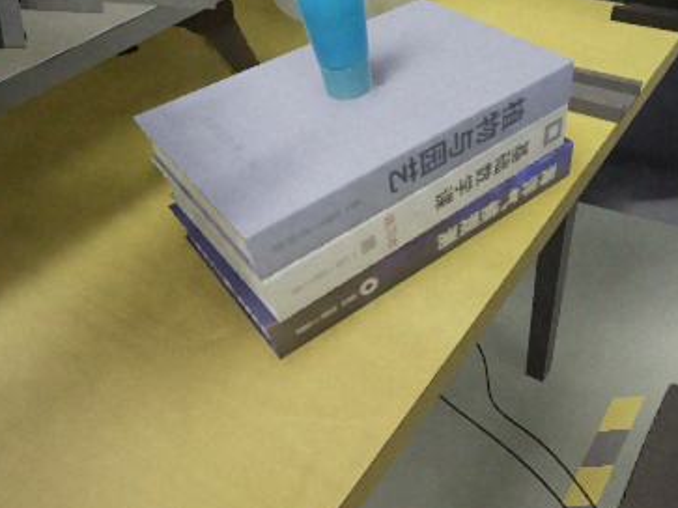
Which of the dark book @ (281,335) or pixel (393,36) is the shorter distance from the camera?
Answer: dark book @ (281,335)
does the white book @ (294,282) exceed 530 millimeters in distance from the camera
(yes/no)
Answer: No
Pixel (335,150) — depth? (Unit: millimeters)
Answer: 335
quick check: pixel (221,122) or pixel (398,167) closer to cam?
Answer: pixel (398,167)
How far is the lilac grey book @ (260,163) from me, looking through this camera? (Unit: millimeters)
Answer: 338
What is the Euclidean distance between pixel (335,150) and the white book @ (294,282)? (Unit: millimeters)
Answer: 81
